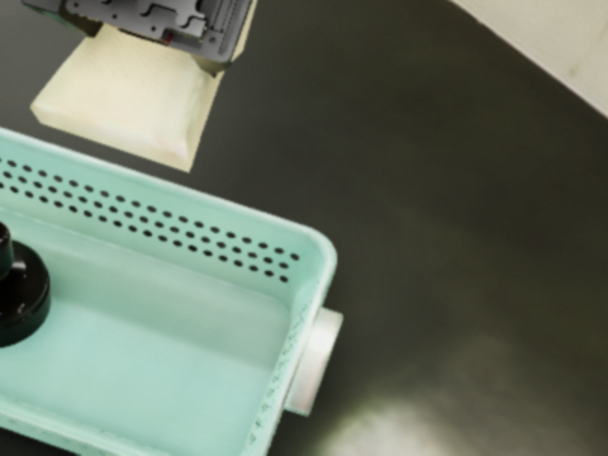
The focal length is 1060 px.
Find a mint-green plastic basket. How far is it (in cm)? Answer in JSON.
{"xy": [199, 351], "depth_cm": 63.8}
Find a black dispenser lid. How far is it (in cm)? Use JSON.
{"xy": [6, 298], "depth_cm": 60.7}
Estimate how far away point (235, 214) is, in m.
0.647
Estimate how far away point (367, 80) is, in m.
0.840
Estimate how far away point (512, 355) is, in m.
0.675
